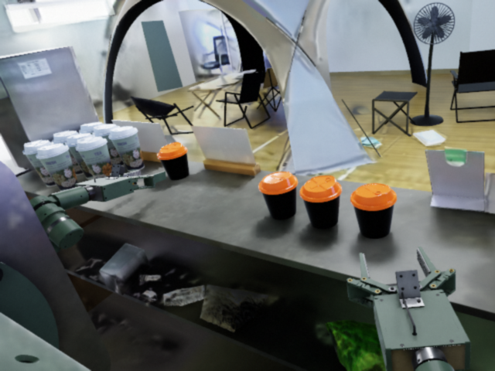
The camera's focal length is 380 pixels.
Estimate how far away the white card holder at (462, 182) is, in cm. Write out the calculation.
Physical size ≈ 11.2 cm
Edge pixels: (430, 178), (484, 178)
Apparent size = 484 - 430 = 54 px
Distance = focal length × physical size / apparent size = 380 × 11.2 / 54 = 78.8 cm
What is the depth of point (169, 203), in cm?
105.9
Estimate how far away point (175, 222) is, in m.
0.958
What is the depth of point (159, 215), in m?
1.007
